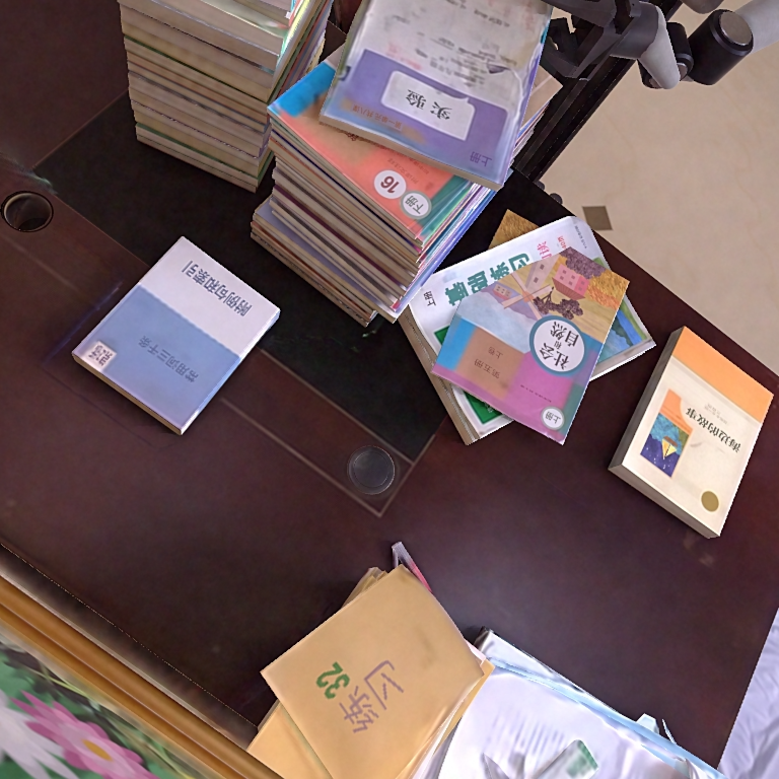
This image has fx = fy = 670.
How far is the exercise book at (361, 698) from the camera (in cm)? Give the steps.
Physical size ≈ 16.9 cm
Opposite edges: (307, 740), (456, 626)
Size in the image = √((456 - 307)² + (740 - 626)²) = 188 px
Depth = focal length · physical size / size in the image = 670 · 16.9 / 188 = 60.2 cm
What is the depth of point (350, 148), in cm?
62.8
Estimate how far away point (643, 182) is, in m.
2.067
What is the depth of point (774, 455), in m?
0.958
